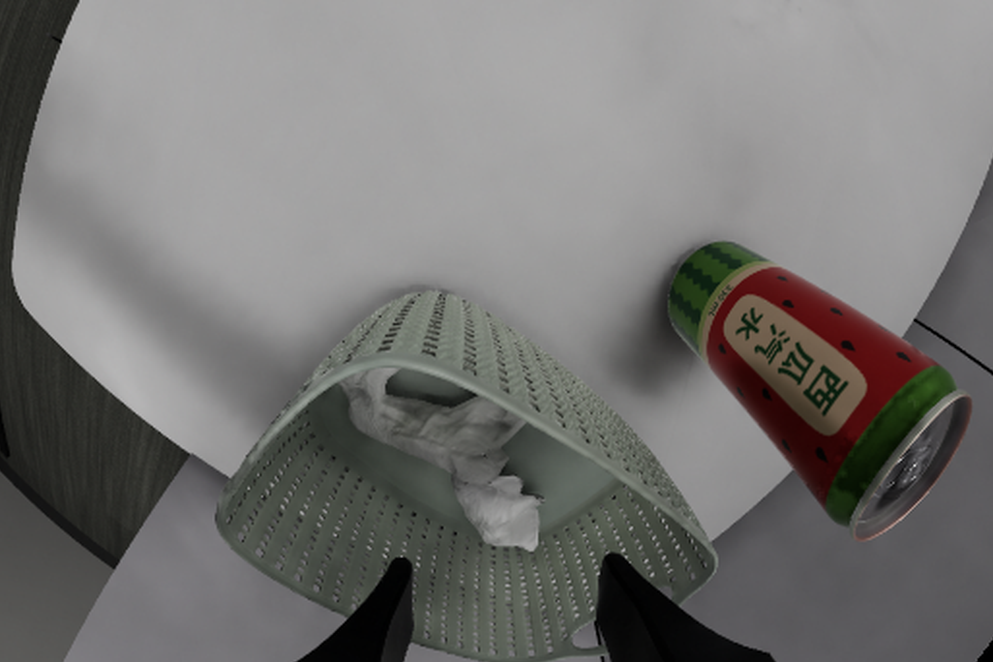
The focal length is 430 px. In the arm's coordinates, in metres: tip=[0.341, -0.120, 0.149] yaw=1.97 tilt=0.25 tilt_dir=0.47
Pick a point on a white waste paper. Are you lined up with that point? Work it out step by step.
White waste paper: at (510, 508)
Going straight down, the gripper lands at: (492, 412)
Error right in the picture: about 0.011 m
Error up in the picture: about -0.064 m
Picture right, in the arm's axes = (cos(yaw), sin(yaw)) = (cos(1.97), sin(1.97)) = (-0.389, 0.921)
Picture up, in the arm's axes = (-sin(yaw), cos(yaw)) = (-0.921, -0.389)
Move = error right * picture right + error up * picture up = 0.011 * (-0.389, 0.921) + (-0.064) * (-0.921, -0.389) = (0.055, 0.035) m
New position = tip + move = (0.341, -0.120) + (0.055, 0.035) = (0.396, -0.085) m
Length of the move = sqrt(0.055^2 + 0.035^2) = 0.065 m
Lined up (within 0.02 m)? 0.065 >= 0.02, so no
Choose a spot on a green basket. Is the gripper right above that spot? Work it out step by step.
Green basket: at (446, 359)
Going straight down, the gripper lands at: (492, 412)
Error right in the picture: about -0.017 m
Error up in the picture: about 0.072 m
Picture right, in the arm's axes = (cos(yaw), sin(yaw)) = (cos(1.97), sin(1.97)) = (-0.389, 0.921)
Picture up, in the arm's axes = (-sin(yaw), cos(yaw)) = (-0.921, -0.389)
Move = error right * picture right + error up * picture up = -0.017 * (-0.389, 0.921) + 0.072 * (-0.921, -0.389) = (-0.060, -0.044) m
New position = tip + move = (0.341, -0.120) + (-0.060, -0.044) = (0.281, -0.164) m
Length of the move = sqrt((-0.060)^2 + (-0.044)^2) = 0.074 m
Lined up (within 0.02 m)? 0.074 >= 0.02, so no
